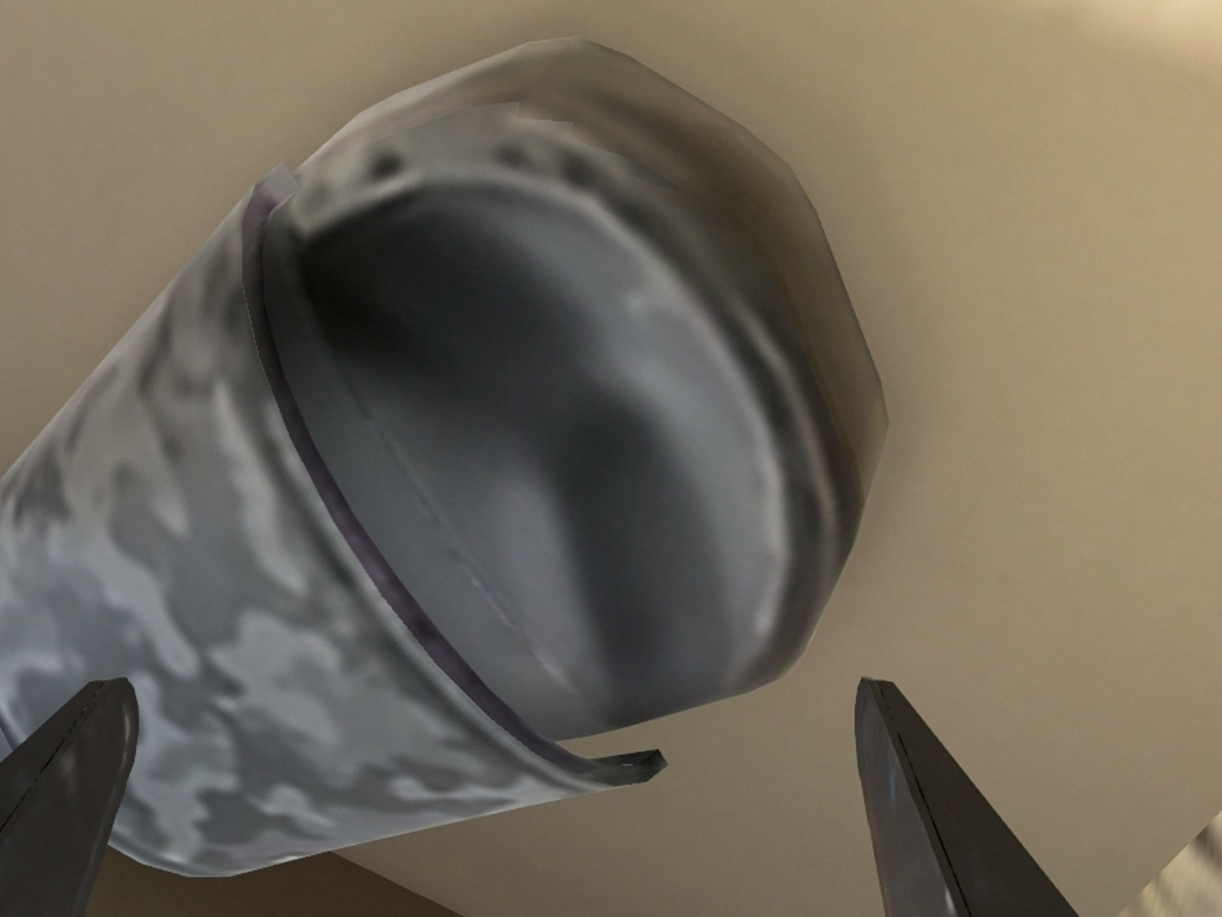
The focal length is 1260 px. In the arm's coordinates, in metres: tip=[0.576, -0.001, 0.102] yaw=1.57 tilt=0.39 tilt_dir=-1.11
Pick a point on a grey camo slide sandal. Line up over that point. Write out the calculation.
Grey camo slide sandal: at (534, 470)
Going straight down, the gripper lands at: (784, 146)
Error right in the image ≈ -0.029 m
Error up in the image ≈ -0.049 m
Image right, in the arm's axes = (cos(yaw), sin(yaw)) = (cos(1.57), sin(1.57)) = (0.001, 1.000)
Image up, in the arm's axes = (-sin(yaw), cos(yaw)) = (-1.000, 0.001)
Move = error right × image right + error up × image up = -0.029 × (0.001, 1.000) + (-0.049) × (-1.000, 0.001) = (0.049, -0.029) m
Target = tip + move = (0.576, -0.001) + (0.049, -0.029) = (0.625, -0.030) m
Distance to move = √(0.049² + (-0.029)²) = 0.057 m
Lined up before moving (within 0.02 m)? 0.057 ≥ 0.02, so no
